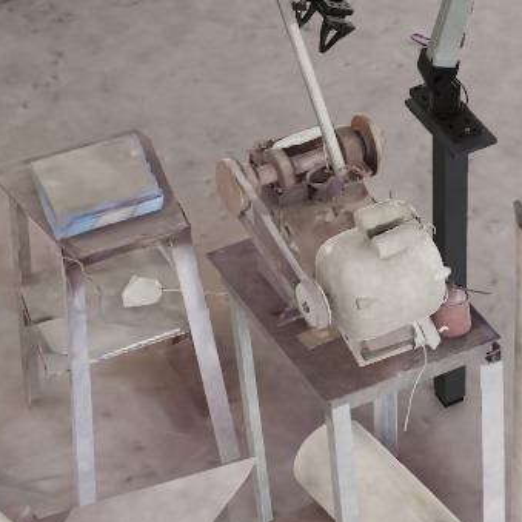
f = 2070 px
What is the width of the flat blue box in feet?
=> 0.8
Report the depth value at the flat blue box. Use feet.
=> 14.0
distance camera the white charger plug
Use feet.
=> 14.9
distance from camera to the long straight bar at [321, 110] in feet?
=> 12.2
Find the distance between the long straight bar at [321, 110] and the white charger plug at [136, 285]. Use feet.
=> 3.1
